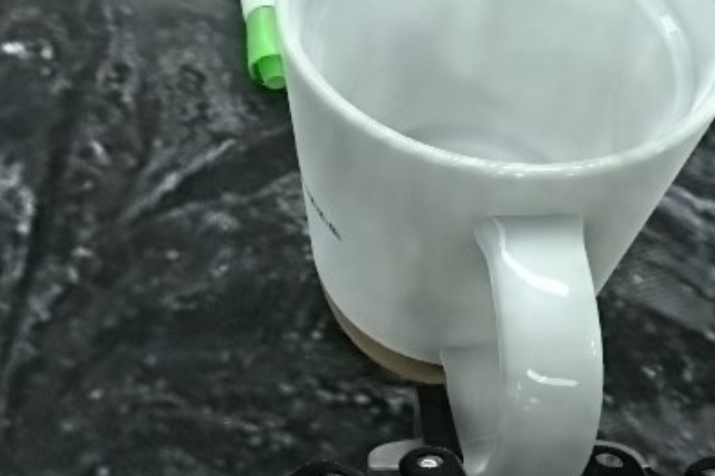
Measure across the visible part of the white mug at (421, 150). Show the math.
Real span ≈ 7.2 cm
Edge pixels: (290, 100), (636, 233)
Apparent span = sqrt((636 - 290)^2 + (233 - 100)^2) = 371 px
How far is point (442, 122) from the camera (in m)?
0.204
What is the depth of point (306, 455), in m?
0.207
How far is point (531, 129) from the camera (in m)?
0.196
